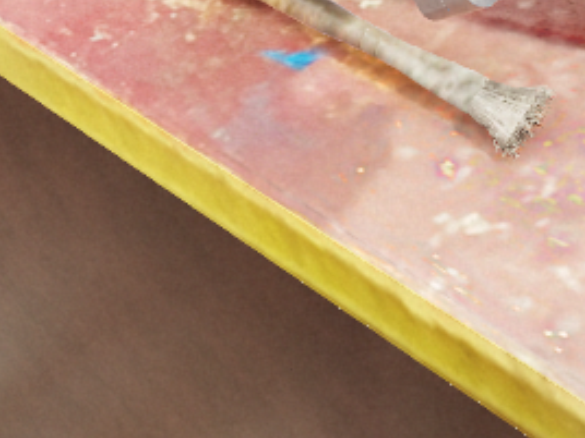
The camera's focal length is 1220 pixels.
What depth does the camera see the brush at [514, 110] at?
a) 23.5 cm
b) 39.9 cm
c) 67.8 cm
b
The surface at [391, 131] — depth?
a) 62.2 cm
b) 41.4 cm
b
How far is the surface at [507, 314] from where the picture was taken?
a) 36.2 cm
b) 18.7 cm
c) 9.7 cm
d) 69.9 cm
a
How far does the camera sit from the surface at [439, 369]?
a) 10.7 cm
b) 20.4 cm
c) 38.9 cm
c
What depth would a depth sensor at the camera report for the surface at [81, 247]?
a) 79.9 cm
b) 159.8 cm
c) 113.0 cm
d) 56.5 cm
a
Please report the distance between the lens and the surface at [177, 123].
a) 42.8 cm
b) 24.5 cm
a
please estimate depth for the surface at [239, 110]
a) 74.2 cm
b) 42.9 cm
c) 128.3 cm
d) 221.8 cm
b
